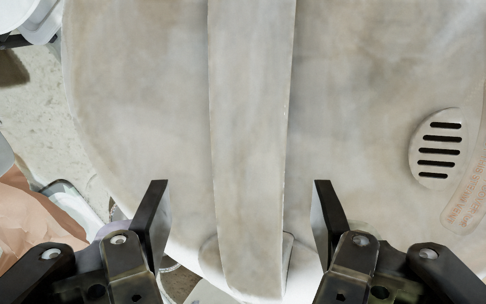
Prompt: Distance, please: fingertips to the point at x=284, y=236.
(A) 0.34 meters
(B) 0.06 meters
(C) 0.19 meters
(D) 0.11 meters
Response: B

Prompt: The point at x=208, y=88 within 0.045 meters of the fingers' ends?
(A) No
(B) Yes
Response: A

Prompt: does the gripper need to shift left to line up with the point at x=116, y=185
(A) Yes
(B) No
Response: A

Prompt: Tell me how much farther the gripper must advance to line up with the point at x=116, y=185.
(A) 0.25 meters
(B) 0.13 meters
(C) 0.06 meters
(D) 0.03 meters
Response: C

